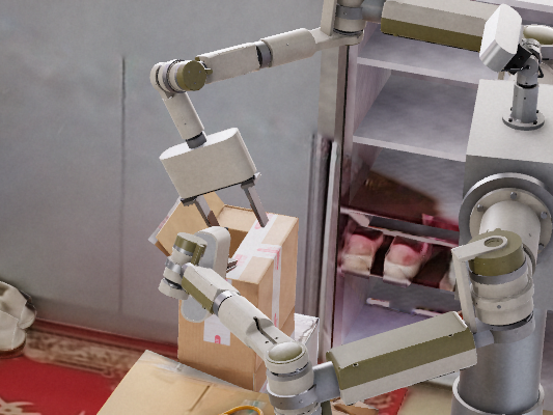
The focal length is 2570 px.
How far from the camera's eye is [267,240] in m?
4.533

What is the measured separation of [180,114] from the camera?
4.370 m

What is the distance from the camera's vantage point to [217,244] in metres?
4.231

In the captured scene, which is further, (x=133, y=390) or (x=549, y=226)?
(x=133, y=390)

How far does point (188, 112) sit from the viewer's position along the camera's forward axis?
4.373 metres

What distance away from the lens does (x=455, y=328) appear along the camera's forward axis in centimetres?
384.2

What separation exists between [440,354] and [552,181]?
377mm

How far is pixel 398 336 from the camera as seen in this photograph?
3.852 meters

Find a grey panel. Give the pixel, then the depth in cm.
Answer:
(326, 221), 589.3 cm

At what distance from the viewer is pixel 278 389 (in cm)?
379.6

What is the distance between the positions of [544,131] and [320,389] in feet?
2.003

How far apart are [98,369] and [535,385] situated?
1972mm

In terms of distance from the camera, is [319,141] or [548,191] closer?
[548,191]

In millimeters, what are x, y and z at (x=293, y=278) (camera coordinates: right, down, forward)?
(30, 129, 4642)

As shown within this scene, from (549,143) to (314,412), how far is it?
0.606 metres

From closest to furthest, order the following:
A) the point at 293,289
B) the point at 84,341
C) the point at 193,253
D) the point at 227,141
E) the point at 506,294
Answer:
the point at 506,294, the point at 193,253, the point at 227,141, the point at 293,289, the point at 84,341

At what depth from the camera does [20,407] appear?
5.969 meters

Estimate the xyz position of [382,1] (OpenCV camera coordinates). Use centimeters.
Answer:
(18.5, -36.0, 448.7)
